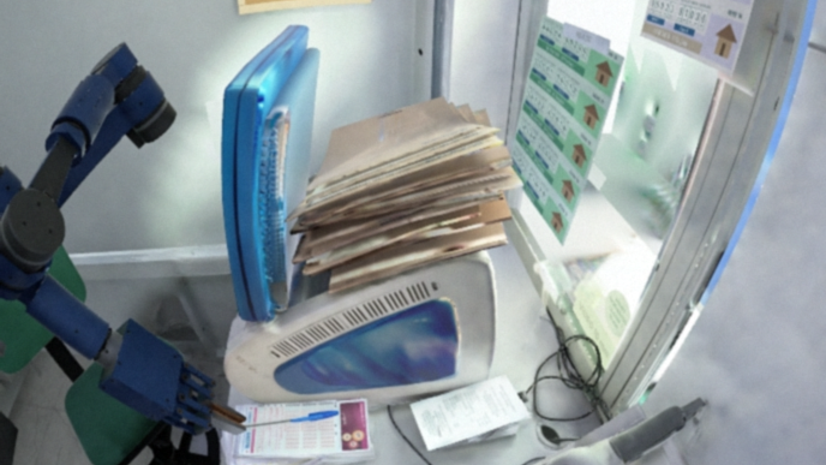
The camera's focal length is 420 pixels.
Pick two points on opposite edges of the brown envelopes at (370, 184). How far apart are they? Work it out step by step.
Physical size ≈ 22.9 cm
Edge pixels: (290, 212), (500, 139)
Size in the image = √((500 - 290)² + (212 - 139)²) = 222 px
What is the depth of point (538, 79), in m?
0.739
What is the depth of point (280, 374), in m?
0.488
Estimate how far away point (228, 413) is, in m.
0.421
